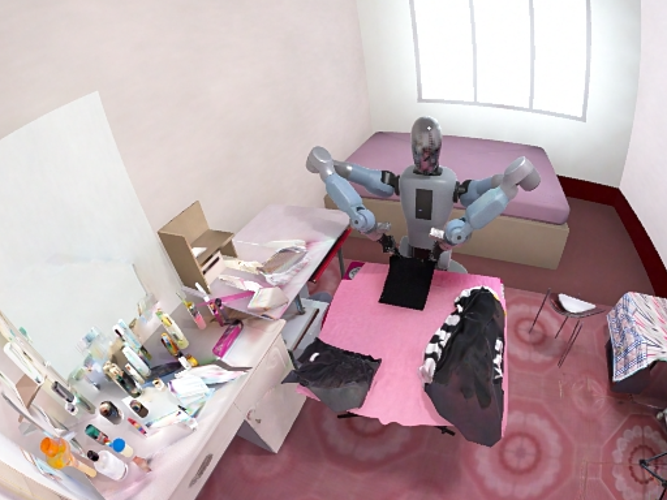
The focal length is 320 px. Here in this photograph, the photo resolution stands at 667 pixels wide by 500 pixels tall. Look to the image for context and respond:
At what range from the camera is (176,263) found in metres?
1.285

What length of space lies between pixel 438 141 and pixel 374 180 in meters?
0.363

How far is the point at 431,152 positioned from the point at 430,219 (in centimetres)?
31.4

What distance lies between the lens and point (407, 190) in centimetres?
141.4

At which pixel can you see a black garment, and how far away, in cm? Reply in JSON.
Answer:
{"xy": [468, 401], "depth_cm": 90.4}

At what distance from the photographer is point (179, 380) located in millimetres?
977

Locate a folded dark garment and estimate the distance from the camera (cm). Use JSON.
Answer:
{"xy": [317, 365], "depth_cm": 115.6}

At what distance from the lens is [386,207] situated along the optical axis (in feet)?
8.258

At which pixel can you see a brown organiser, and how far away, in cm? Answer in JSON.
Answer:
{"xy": [193, 218], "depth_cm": 137.3}

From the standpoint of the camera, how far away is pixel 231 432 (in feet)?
3.319

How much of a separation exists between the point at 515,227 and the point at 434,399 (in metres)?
1.669

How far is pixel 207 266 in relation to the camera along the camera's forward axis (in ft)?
4.393

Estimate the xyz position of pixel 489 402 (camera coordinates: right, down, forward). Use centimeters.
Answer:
(52.1, 50.1, 90.0)

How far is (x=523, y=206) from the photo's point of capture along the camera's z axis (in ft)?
6.616

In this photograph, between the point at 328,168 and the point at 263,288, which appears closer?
the point at 263,288

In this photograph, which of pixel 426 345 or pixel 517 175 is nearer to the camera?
pixel 517 175

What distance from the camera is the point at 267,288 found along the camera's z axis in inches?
49.55

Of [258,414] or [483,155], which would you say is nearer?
[258,414]

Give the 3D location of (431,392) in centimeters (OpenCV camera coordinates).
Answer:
(33.2, 47.3, 97.0)

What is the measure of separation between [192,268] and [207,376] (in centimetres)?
45.5
